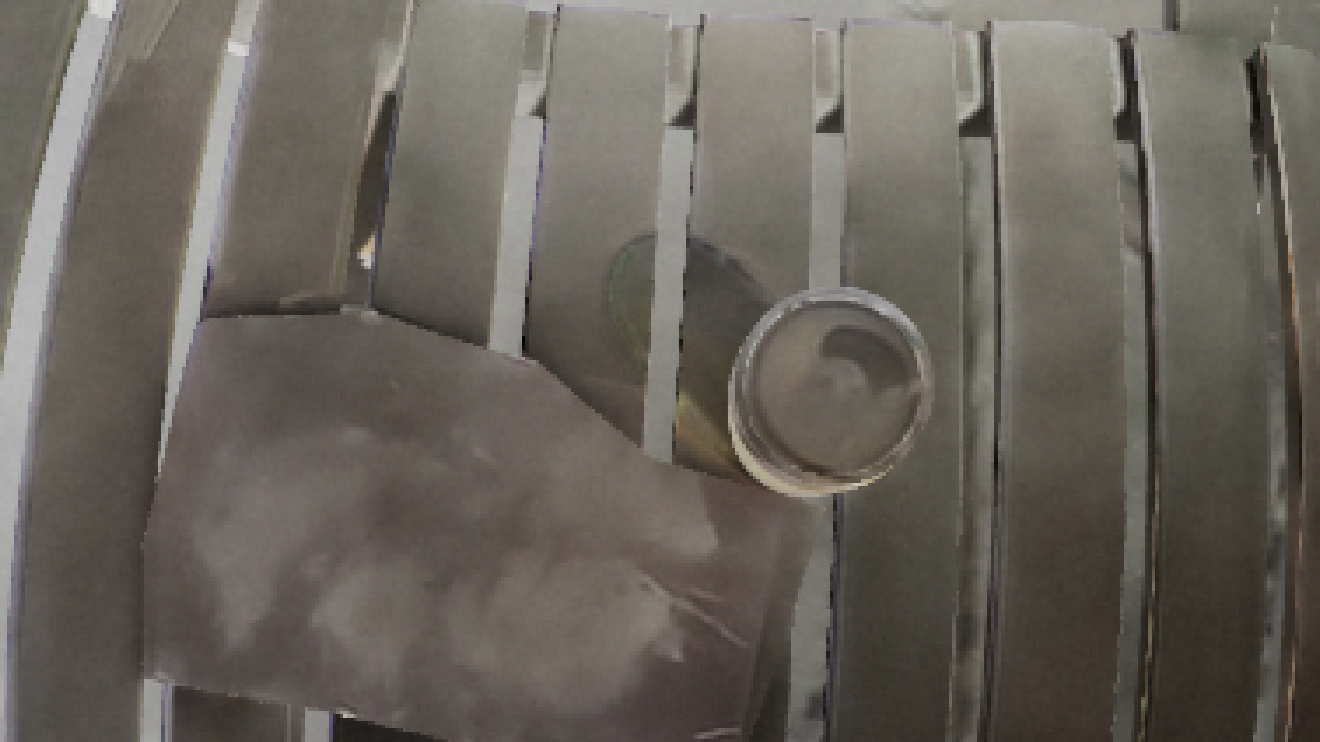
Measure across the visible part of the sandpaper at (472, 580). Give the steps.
True size ≈ 14.0 cm
Opposite edges: (441, 737), (517, 357)
Size in the image = sqrt((517 - 441)^2 + (737 - 357)^2) = 388 px
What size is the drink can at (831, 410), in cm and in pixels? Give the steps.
True size ≈ 5.7 cm
Opposite edges: (831, 287), (831, 493)
Size in the image = 493 - 287 = 206 px
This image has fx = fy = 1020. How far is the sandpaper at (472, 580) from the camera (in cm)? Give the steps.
Distance = focal length * true size / size in the image = 1020 * 14.0 / 388 = 36.8 cm
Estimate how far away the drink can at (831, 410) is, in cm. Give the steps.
Distance = focal length * true size / size in the image = 1020 * 5.7 / 206 = 28.2 cm
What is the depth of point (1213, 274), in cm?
35.5
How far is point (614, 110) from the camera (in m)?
0.40
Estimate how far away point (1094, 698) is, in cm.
33.5
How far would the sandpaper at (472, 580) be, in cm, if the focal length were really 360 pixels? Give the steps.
Distance = focal length * true size / size in the image = 360 * 14.0 / 388 = 13.0 cm
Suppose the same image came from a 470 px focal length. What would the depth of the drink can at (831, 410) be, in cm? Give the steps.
Distance = focal length * true size / size in the image = 470 * 5.7 / 206 = 13.0 cm
